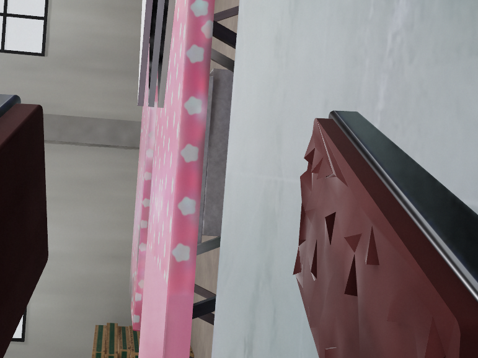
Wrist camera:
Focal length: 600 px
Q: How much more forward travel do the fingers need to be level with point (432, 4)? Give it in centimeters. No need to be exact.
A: Looks like 35 cm.
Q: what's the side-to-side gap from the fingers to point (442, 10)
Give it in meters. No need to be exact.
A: Approximately 0.16 m right.
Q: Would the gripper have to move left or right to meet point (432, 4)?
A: Right, judging by the image.
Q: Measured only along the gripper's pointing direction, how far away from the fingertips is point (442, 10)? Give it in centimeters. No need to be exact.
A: Approx. 33 cm.
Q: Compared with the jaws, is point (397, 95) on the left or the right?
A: Right, that's it.
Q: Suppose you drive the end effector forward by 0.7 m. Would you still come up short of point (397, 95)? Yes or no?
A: no
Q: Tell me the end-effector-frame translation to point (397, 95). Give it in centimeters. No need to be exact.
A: Go 15 cm right, 8 cm down and 37 cm forward.
